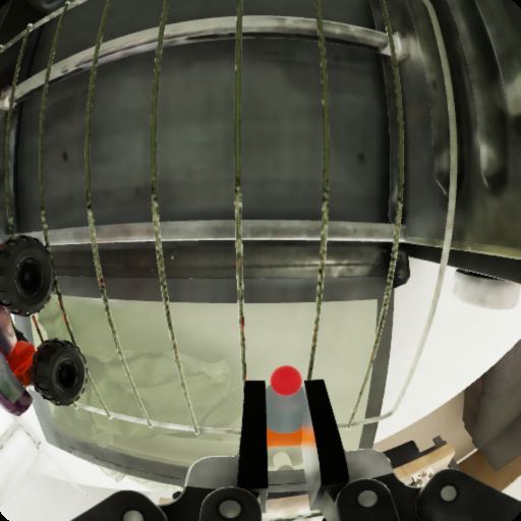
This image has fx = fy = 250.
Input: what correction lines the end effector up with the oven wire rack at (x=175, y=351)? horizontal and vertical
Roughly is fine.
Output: 4 cm to the left, 2 cm up
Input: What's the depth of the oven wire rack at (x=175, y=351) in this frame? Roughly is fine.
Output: 8 cm
